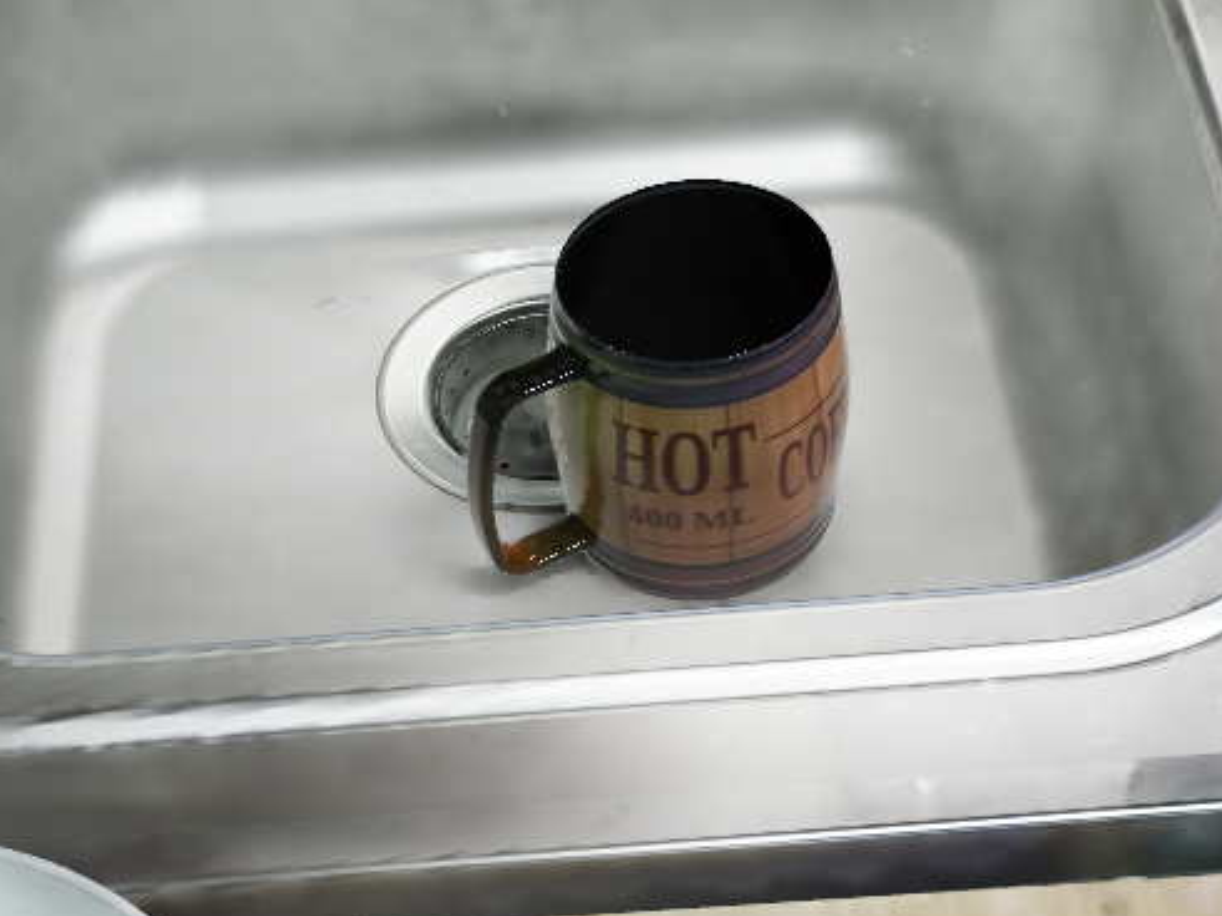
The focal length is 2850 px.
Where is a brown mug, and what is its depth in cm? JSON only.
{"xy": [698, 357], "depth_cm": 96.0}
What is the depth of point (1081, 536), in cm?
92.2
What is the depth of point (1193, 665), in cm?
70.6
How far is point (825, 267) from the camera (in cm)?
89.7
